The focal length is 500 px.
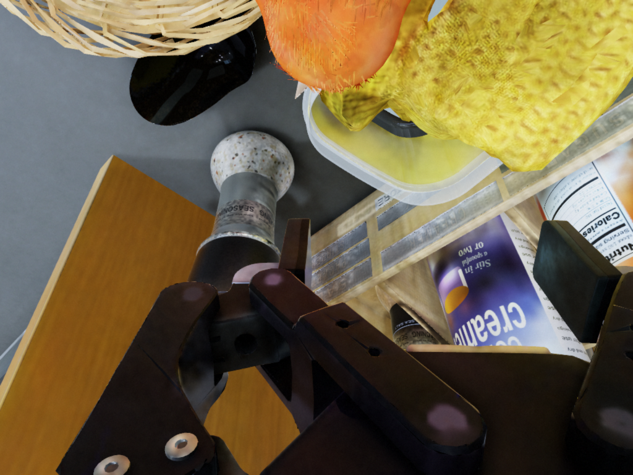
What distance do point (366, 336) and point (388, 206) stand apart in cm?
27.5

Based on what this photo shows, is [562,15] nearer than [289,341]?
No

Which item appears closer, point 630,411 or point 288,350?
point 630,411

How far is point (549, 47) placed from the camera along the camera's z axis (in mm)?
215

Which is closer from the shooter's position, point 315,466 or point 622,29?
point 315,466

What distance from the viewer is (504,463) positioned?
0.248 feet

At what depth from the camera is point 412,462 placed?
7.6 centimetres

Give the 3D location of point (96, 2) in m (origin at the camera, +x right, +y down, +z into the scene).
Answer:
(-0.105, -0.112, 0.236)

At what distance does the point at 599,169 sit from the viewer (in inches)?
10.19

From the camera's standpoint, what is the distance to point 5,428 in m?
0.231

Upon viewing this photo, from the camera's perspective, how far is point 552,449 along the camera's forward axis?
7.8cm

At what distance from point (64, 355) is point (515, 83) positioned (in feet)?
0.869

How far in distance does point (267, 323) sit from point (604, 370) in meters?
0.070

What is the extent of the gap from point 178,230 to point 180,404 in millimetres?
301

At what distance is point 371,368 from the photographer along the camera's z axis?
8.5 centimetres

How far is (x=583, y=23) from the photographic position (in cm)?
21.0

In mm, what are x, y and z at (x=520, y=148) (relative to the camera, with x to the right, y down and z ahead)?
(94, -41, 230)
